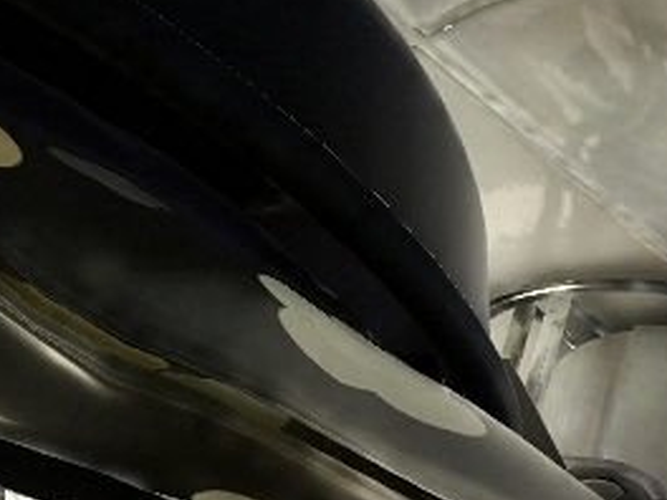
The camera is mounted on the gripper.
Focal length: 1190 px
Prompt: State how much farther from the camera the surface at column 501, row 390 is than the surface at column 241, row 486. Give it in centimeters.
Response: Something like 5.2 cm.

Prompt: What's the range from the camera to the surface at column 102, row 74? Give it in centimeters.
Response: Maybe 19.6 cm.

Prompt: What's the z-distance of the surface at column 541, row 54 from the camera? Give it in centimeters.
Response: The depth is 21.6 cm.

